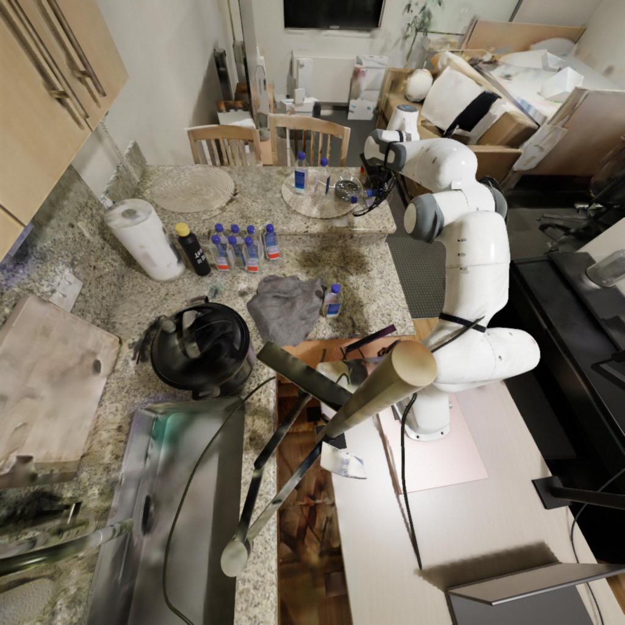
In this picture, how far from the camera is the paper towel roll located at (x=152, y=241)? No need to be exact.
85 centimeters
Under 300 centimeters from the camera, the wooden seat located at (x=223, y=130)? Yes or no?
Yes
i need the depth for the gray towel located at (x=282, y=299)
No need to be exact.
99 centimeters
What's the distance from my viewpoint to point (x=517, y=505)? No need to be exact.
70 centimeters
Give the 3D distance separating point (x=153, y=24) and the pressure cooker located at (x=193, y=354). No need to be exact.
201 centimeters
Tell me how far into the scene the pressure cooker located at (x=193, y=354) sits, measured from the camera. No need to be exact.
60 centimeters
